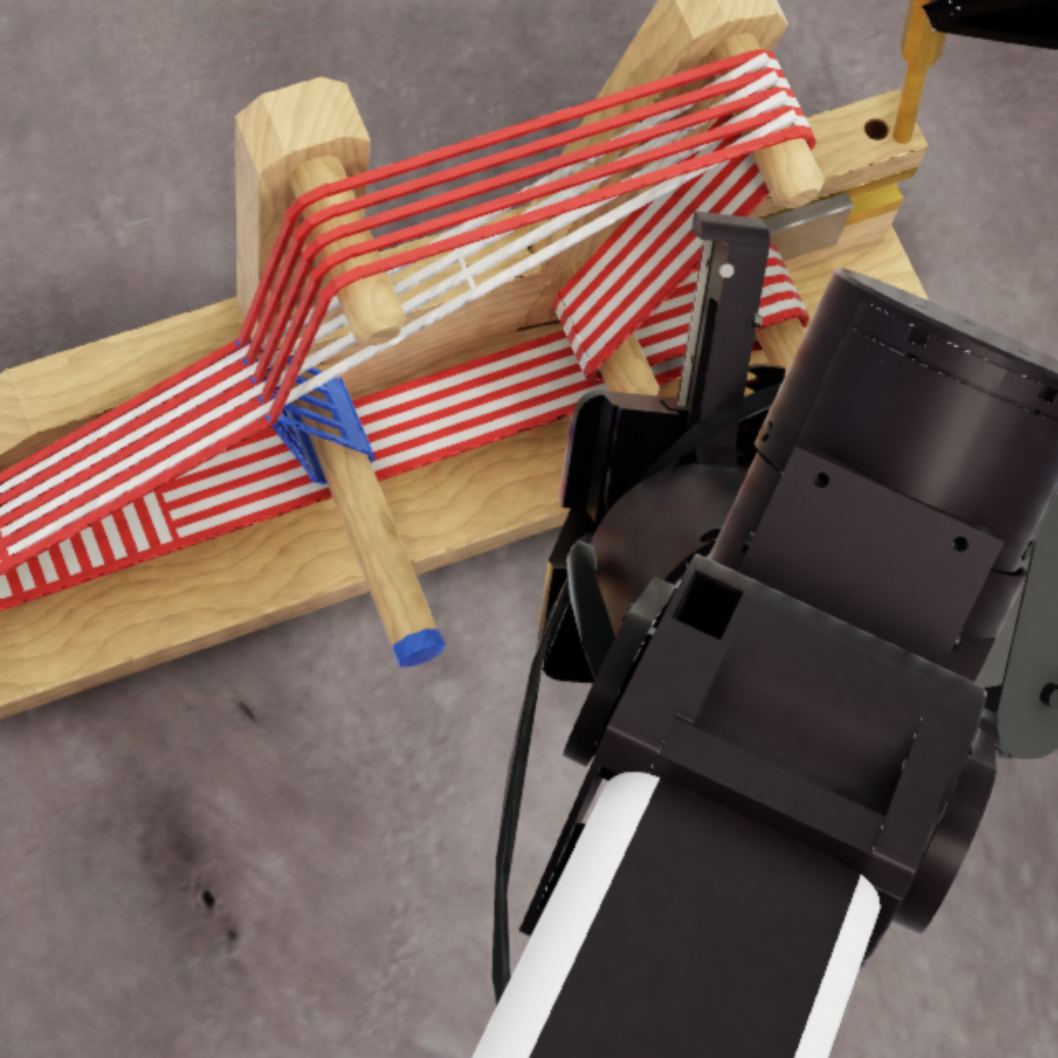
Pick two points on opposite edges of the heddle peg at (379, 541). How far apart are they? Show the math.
Real span ≈ 1.4 cm
Edge pixels: (355, 552), (399, 534)
Span in pixels = √((399 - 355)² + (552 - 534)²) = 48 px
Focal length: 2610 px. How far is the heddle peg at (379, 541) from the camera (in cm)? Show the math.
Depth = focal length × real span / span in pixels = 2610 × 1.4 / 48 = 76.1 cm
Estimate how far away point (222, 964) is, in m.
0.771
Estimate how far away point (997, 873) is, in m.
0.804
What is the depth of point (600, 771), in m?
0.468
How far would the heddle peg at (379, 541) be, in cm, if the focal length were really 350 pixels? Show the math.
Depth = focal length × real span / span in pixels = 350 × 1.4 / 48 = 10.2 cm
